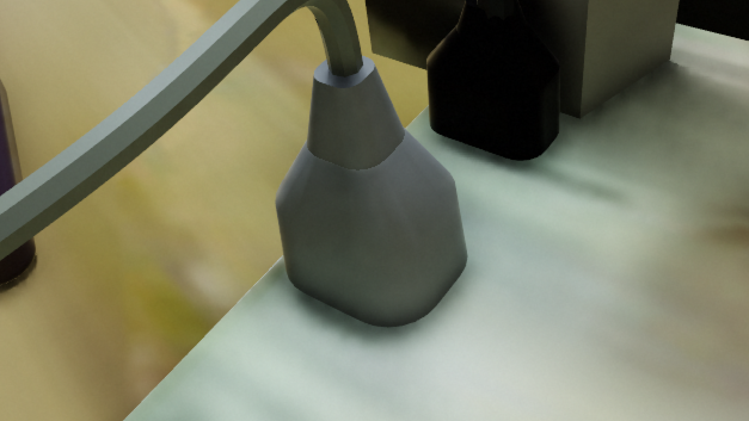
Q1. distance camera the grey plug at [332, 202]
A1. 11.6 cm.

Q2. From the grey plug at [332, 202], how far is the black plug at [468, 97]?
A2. 3.8 cm.

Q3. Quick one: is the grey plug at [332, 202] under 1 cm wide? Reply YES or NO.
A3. NO.

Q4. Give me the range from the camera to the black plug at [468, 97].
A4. 14.2 cm.

